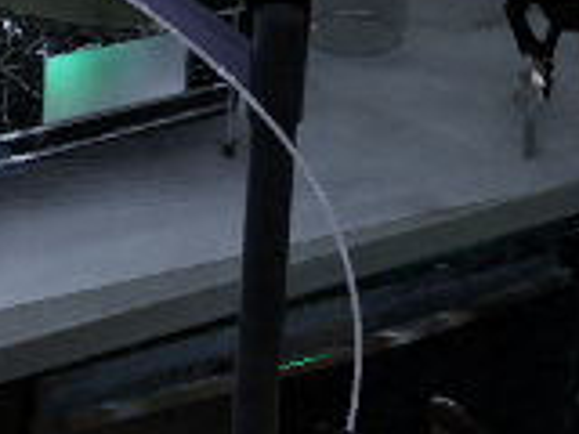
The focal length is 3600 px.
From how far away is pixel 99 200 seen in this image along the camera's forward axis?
3.320 m

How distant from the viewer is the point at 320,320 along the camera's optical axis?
3285 mm

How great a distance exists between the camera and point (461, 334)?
3399 millimetres

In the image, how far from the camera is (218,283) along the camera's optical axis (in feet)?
10.486

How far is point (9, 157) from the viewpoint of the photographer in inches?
127.93

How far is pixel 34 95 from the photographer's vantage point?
10.898ft

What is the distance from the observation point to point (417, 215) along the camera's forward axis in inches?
130.97

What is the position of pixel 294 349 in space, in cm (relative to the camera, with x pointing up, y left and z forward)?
(-12.1, -0.5, 328.3)

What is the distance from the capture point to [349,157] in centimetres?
342.2

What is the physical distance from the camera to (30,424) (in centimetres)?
315.2
